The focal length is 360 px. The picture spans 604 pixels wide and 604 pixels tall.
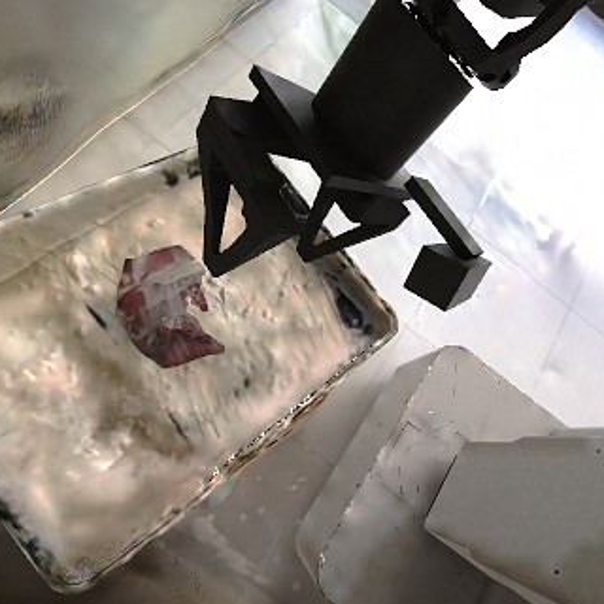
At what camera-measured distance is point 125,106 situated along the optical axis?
99.9 centimetres

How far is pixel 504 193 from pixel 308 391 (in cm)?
113.9

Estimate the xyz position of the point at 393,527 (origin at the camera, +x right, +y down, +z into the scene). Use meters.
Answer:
(0.153, 0.375, 0.545)

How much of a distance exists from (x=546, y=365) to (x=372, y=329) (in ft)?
2.883

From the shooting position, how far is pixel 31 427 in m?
0.295

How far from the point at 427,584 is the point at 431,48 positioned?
27.00 inches

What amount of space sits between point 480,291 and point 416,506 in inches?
26.74

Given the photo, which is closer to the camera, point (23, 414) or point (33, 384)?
point (23, 414)

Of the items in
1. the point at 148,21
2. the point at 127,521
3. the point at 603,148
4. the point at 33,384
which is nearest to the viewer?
the point at 127,521

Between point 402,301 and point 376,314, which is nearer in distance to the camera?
point 376,314

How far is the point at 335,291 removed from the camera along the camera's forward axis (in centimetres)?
40.1

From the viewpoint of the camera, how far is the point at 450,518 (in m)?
0.484

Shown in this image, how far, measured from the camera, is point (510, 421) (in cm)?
65.0

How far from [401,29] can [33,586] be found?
1.668ft

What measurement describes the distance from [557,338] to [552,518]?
0.847 m

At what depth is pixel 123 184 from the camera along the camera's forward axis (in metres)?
0.363

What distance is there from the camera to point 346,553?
52.0 centimetres

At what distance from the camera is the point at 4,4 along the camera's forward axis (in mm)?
506

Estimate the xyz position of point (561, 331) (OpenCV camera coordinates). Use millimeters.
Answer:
(784, 97, 1038)

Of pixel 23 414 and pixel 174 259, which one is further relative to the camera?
pixel 174 259

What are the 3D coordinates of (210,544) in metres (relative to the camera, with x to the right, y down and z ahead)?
(-0.181, 0.496, 0.690)

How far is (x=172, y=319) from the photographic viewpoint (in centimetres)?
36.3

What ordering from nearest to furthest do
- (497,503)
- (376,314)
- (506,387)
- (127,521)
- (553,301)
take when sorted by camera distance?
1. (127,521)
2. (376,314)
3. (497,503)
4. (506,387)
5. (553,301)
